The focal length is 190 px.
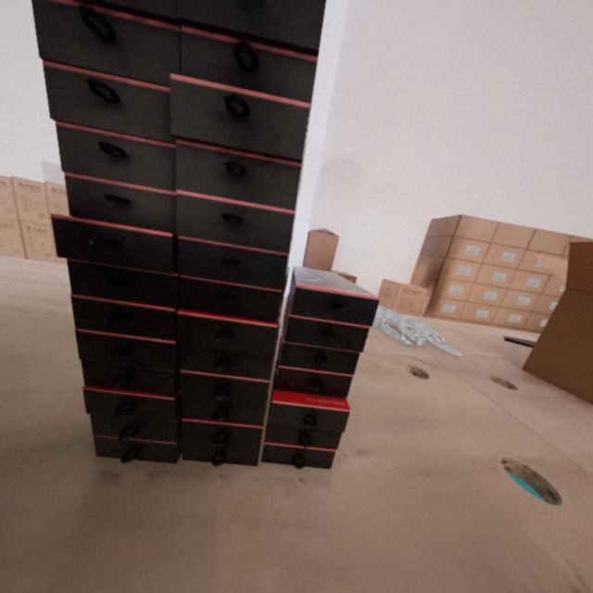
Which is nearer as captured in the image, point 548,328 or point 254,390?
point 254,390

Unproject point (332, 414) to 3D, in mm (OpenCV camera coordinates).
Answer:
(34, 114, 179)

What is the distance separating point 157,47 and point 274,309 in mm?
166

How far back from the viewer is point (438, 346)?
56.5cm

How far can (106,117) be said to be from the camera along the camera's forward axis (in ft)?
0.366

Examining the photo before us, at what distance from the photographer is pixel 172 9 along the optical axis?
0.097 metres

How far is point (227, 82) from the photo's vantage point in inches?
4.21

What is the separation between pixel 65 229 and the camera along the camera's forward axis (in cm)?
12.1

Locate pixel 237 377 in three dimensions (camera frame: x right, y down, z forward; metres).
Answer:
(-0.051, 0.070, 0.159)

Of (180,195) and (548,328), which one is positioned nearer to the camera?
(180,195)

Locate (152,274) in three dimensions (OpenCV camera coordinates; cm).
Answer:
(-10.5, -1.6, 13.5)

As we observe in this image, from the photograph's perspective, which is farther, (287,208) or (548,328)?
(548,328)

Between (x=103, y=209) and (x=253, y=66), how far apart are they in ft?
0.431

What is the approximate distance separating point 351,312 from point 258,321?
0.083 metres

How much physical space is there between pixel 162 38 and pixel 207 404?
0.251 m

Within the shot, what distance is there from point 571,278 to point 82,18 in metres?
0.850

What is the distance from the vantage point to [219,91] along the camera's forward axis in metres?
0.100

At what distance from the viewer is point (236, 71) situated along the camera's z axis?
10.6 centimetres

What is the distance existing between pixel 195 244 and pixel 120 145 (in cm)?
7.4

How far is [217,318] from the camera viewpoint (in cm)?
14.0

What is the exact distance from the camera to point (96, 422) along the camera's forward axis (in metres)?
0.168
